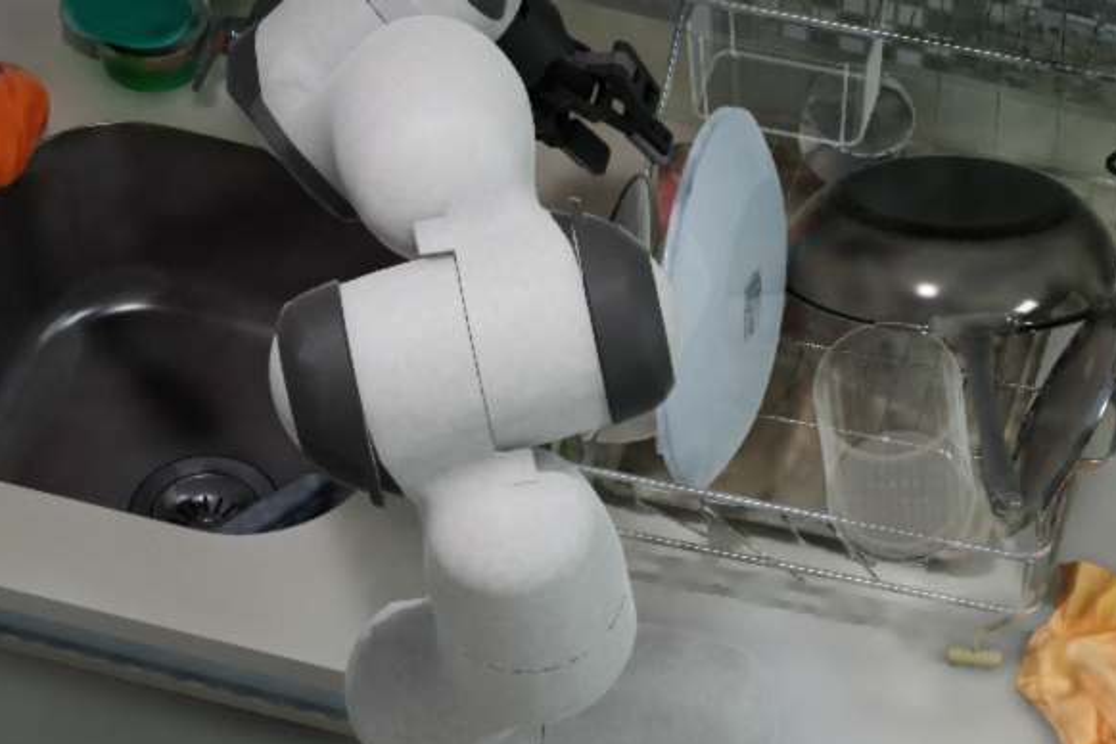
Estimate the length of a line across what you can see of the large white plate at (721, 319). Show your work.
Real size ≈ 25.0 cm
Opposite edges: (718, 475), (735, 107)
Size in the image = √((735 − 718)² + (475 − 107)²) = 368 px
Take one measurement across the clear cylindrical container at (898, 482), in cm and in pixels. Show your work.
Real size ≈ 9.6 cm
Opposite edges: (822, 451), (966, 434)
Size in the image = √((966 − 822)² + (451 − 434)²) = 145 px
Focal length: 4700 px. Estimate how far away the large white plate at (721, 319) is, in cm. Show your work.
Distance from the camera = focal length × real size ÷ size in the image = 4700 × 25.0 ÷ 368 = 319.3 cm
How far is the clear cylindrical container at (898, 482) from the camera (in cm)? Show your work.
Distance from the camera = focal length × real size ÷ size in the image = 4700 × 9.6 ÷ 145 = 311.2 cm
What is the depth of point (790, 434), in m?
3.370
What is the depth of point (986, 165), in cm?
336.7
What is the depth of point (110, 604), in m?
3.270
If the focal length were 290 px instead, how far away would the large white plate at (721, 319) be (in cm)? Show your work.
Distance from the camera = focal length × real size ÷ size in the image = 290 × 25.0 ÷ 368 = 19.7 cm
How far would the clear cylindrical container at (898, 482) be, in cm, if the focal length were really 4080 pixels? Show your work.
Distance from the camera = focal length × real size ÷ size in the image = 4080 × 9.6 ÷ 145 = 270.1 cm
